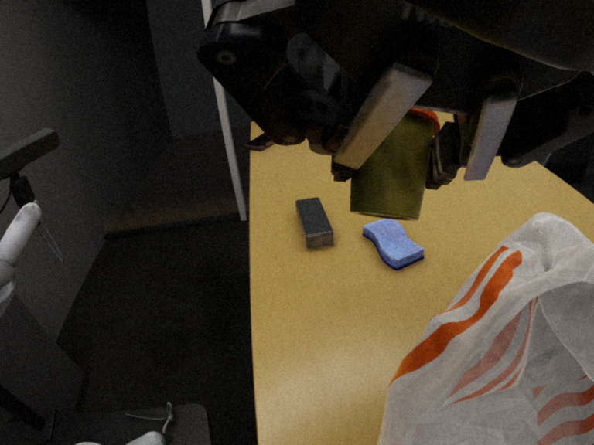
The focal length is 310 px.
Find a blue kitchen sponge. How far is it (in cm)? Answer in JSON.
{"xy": [388, 240], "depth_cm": 51.8}
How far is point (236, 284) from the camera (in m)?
1.901
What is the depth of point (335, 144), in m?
0.115
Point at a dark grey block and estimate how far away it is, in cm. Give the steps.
Location: (315, 232)
Endpoints: (300, 226), (327, 218)
Span in the image = √((327 − 300)² + (226 − 218)²) = 28 px
Physical span ≈ 5.2 cm
Distance from the camera = focal length × physical span ÷ span in the image = 310 × 5.2 ÷ 28 = 57.6 cm
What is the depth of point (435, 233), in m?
0.555
